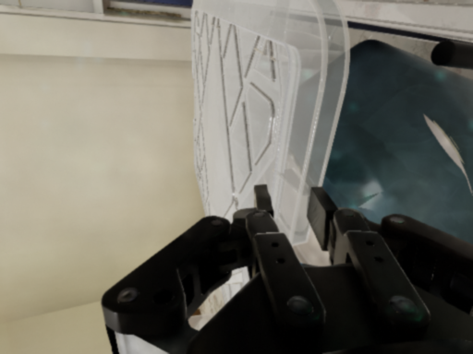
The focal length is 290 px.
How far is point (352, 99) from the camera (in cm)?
25.6
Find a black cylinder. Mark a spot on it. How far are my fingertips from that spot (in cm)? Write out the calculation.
Where the fingertips would meet: pixel (287, 201), depth ≈ 17.4 cm
Black cylinder: pixel (446, 57), depth ≈ 28.9 cm
Ahead = object depth - fingertip depth = 28.9 - 17.4 = 11.5 cm
Right of the fingertips ≈ 17.7 cm
Down from the fingertips ≈ -13.3 cm
Straight-line distance = √(ahead² + right² + down²) = √(11.5² + 17.7² + (-13.3)²) = 24.9 cm
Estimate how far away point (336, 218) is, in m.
0.124
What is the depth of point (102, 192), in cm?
142.1
